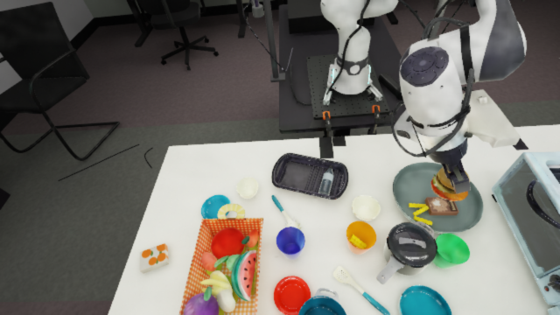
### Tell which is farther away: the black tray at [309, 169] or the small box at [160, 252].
That would be the black tray.

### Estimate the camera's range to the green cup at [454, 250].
Close to 728 millimetres.

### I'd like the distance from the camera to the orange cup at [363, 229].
The camera is 774 millimetres from the orange cup at [363, 229].

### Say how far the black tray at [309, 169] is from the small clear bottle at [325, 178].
It comes to 90 millimetres.

